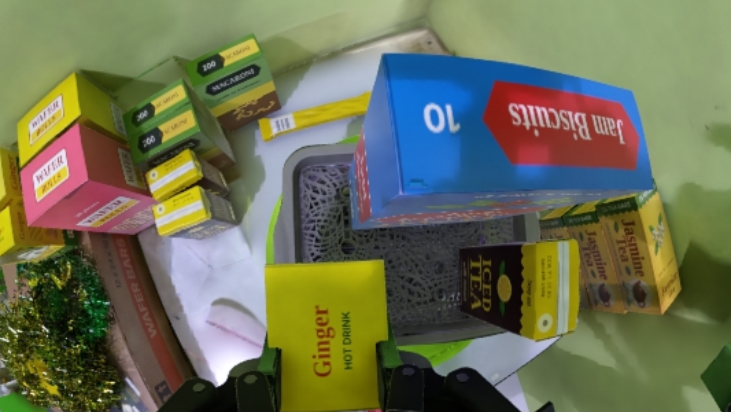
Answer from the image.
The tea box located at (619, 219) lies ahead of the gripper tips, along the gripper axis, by 11 centimetres.
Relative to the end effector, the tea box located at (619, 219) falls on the right.
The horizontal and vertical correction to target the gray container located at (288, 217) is 3 centimetres to the left and 1 centimetre up.
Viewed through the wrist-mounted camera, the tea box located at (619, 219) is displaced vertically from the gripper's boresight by 3 centimetres up.
